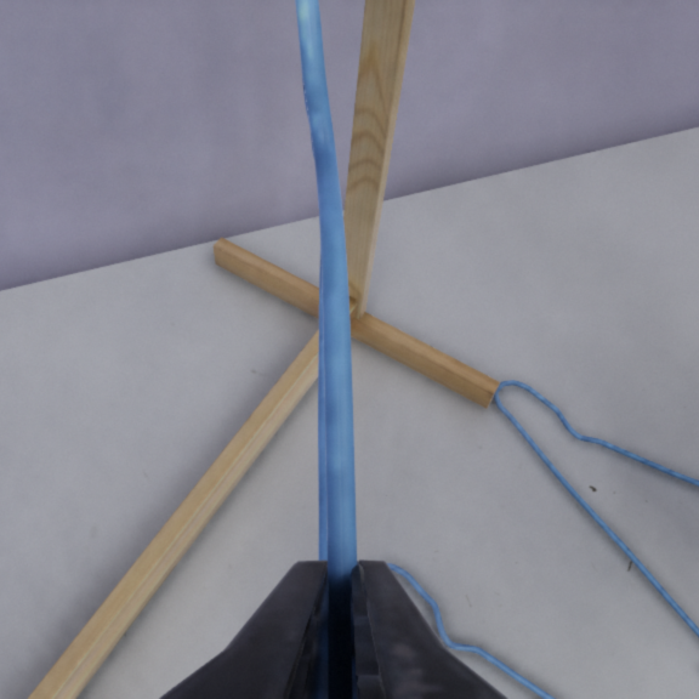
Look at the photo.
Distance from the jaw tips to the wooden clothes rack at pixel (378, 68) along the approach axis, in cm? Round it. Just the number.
36
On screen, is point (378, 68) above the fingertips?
yes
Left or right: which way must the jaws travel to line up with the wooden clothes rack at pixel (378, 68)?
right
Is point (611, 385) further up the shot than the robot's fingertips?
yes
